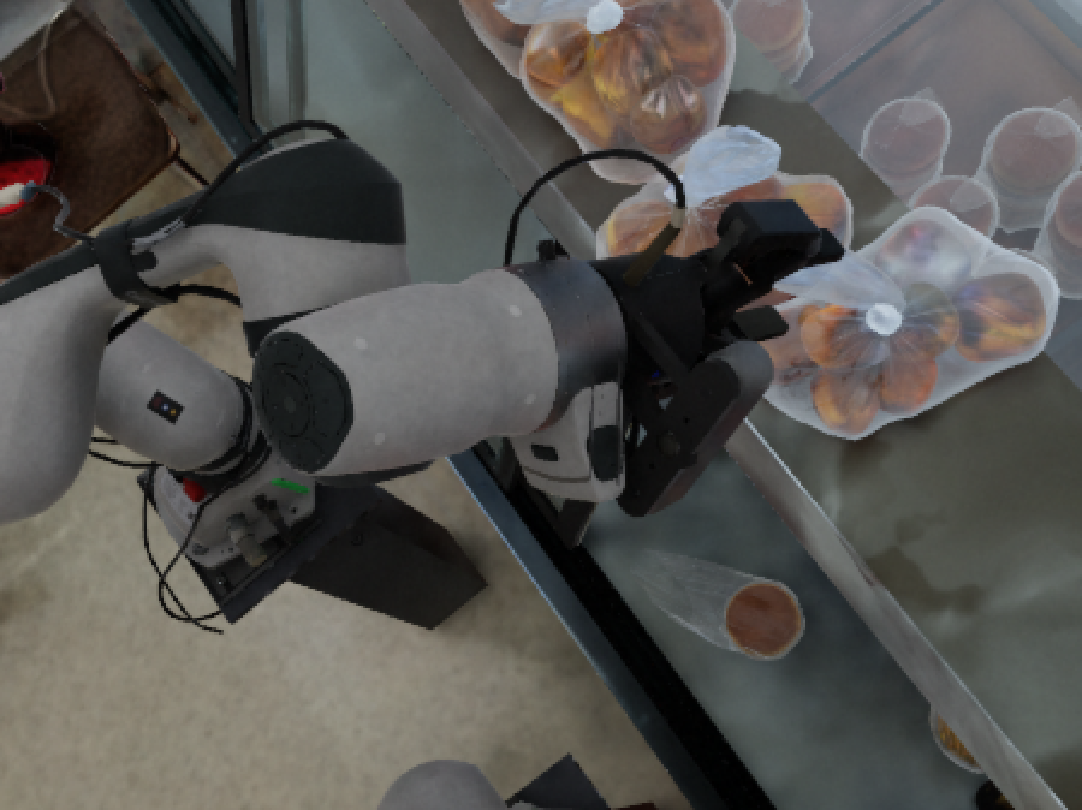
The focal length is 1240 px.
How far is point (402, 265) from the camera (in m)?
0.671
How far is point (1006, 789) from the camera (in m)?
0.843
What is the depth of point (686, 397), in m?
0.627
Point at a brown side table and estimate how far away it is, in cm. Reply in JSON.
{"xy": [80, 92], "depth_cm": 214.6}
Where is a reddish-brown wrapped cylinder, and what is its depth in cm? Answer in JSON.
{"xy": [761, 606], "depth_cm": 128.3}
